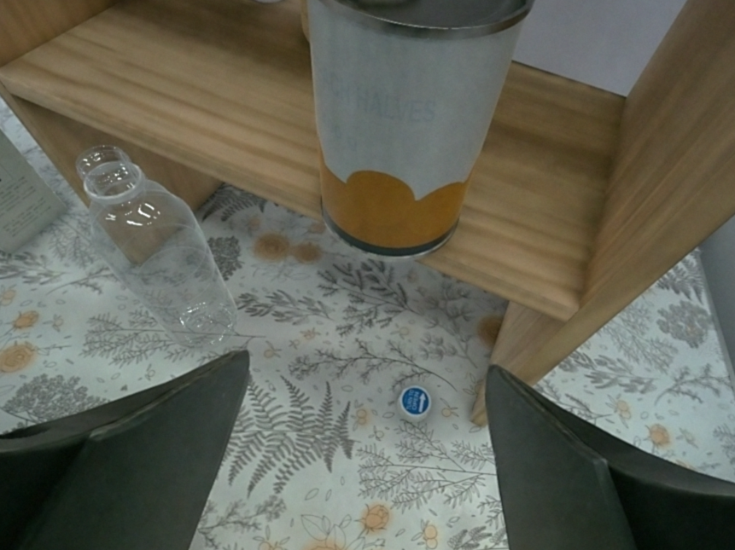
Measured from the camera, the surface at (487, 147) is 10in away.
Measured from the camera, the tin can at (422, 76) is 5in away.
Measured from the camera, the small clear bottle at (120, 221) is 10in away.
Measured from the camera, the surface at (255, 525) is 13in away.
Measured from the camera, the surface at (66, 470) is 3in away.
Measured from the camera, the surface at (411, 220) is 7in away.
